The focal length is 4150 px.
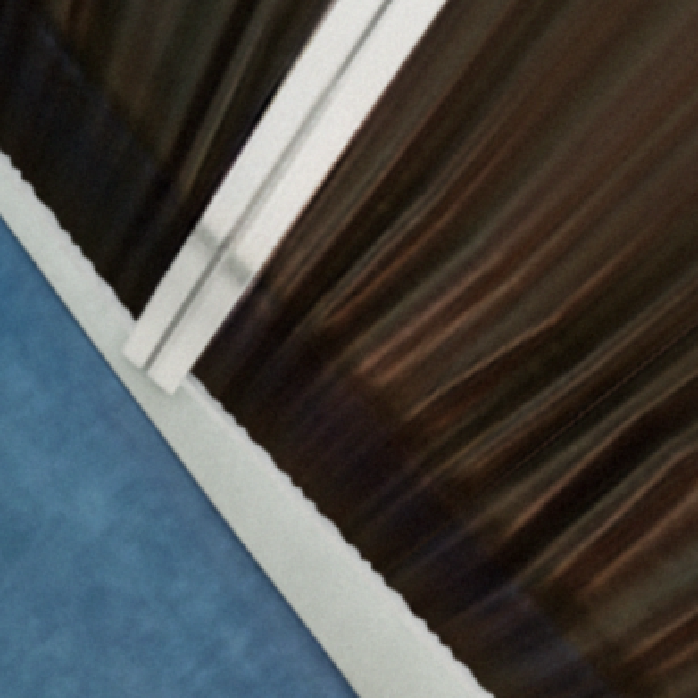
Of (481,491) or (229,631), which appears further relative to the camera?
(481,491)

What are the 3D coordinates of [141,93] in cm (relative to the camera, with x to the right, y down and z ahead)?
(-15.3, -18.8, 306.1)

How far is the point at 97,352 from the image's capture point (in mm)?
2914

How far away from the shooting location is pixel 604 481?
284.4cm

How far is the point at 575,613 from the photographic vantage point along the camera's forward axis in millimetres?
3163

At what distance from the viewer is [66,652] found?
287.2 cm

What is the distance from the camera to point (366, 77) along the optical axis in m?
2.57

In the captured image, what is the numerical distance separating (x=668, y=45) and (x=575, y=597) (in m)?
1.02

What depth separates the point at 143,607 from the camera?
9.468 ft

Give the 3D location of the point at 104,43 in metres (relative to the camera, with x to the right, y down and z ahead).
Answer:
(-0.180, -0.224, 3.055)

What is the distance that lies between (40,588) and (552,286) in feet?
1.56

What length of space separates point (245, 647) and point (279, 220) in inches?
12.24

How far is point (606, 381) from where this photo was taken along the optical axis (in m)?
2.68

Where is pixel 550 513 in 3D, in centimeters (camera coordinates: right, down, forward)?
(14.6, 11.9, 300.6)

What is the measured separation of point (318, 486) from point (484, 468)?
46.0 cm

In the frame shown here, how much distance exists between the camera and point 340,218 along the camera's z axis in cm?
287.8

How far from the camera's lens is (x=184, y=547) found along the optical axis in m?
2.90

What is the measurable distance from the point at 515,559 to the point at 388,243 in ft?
1.44

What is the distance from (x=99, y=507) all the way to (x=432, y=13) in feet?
2.04
